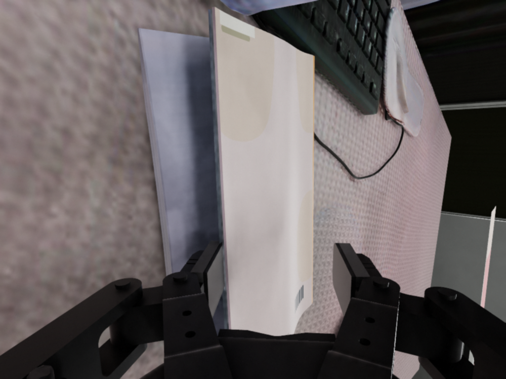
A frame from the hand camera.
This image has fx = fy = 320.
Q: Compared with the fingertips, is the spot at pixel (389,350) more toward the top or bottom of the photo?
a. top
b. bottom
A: b.
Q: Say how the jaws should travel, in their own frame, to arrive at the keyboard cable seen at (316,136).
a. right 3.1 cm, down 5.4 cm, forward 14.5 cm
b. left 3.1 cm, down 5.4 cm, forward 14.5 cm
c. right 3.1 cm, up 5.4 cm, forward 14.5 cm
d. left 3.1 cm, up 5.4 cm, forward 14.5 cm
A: c.
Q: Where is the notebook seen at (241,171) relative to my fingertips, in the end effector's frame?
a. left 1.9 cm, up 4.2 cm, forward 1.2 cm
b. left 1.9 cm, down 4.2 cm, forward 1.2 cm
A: a.
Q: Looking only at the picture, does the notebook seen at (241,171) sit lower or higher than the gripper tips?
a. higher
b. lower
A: a.
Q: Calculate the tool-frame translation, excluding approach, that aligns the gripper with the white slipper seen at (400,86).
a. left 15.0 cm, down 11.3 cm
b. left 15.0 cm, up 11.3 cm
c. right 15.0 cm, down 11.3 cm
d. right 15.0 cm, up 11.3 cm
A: d.
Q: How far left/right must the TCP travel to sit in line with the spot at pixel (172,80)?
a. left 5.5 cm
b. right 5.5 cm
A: a.
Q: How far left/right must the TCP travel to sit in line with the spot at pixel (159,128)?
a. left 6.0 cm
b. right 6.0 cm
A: a.
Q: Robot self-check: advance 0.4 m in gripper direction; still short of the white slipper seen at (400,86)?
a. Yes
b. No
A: b.
